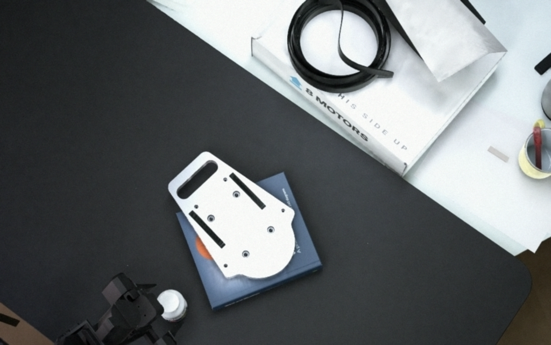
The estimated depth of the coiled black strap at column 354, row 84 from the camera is 2.05 meters.
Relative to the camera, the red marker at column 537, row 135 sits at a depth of 2.05 meters.
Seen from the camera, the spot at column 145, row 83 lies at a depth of 2.16 meters.
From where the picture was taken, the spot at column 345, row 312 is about 2.04 meters away.
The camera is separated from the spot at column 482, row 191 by 2.13 meters.
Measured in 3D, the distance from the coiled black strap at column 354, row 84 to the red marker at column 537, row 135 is 0.38 meters.
